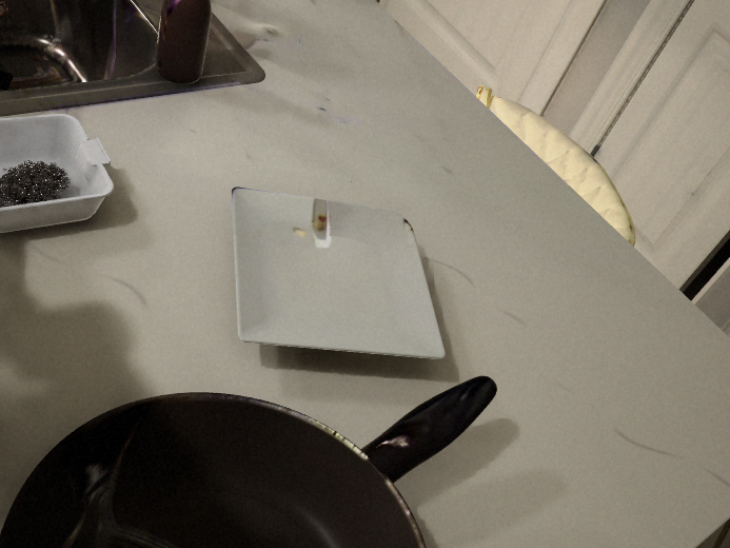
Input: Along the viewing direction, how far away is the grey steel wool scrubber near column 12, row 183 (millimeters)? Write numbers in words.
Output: Seven hundred fifty-nine millimetres.
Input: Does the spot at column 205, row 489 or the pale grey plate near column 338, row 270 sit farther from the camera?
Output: The pale grey plate near column 338, row 270.
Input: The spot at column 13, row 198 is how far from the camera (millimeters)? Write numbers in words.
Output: Seven hundred sixty millimetres.
